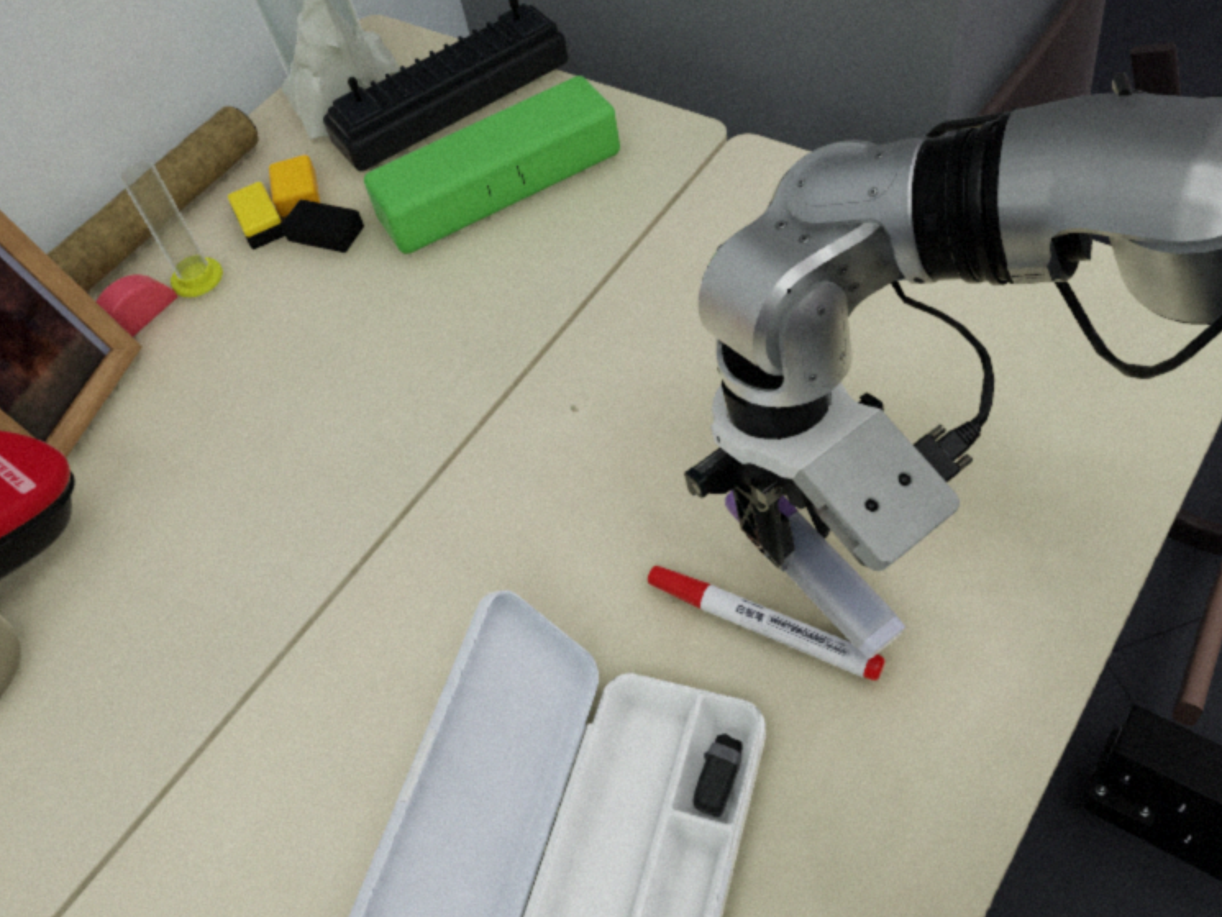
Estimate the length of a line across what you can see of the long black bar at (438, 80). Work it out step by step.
Actual size ≈ 20.4 cm
Edges: (329, 139), (552, 20)
Apparent size = √((552 − 329)² + (139 − 20)²) = 253 px
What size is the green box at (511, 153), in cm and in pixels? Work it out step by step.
Actual size ≈ 19.3 cm
Edges: (377, 218), (611, 106)
Apparent size = √((611 − 377)² + (218 − 106)²) = 259 px
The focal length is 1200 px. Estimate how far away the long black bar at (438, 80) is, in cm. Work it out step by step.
Depth = focal length × actual size / apparent size = 1200 × 20.4 / 253 = 96.8 cm
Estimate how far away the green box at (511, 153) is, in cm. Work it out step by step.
Depth = focal length × actual size / apparent size = 1200 × 19.3 / 259 = 89.4 cm
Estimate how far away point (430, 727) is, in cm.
56.2
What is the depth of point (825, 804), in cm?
60.3
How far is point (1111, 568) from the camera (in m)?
0.658
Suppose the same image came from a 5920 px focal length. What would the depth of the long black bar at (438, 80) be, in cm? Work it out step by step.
Depth = focal length × actual size / apparent size = 5920 × 20.4 / 253 = 477.3 cm
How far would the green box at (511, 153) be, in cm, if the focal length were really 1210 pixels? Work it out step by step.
Depth = focal length × actual size / apparent size = 1210 × 19.3 / 259 = 90.2 cm
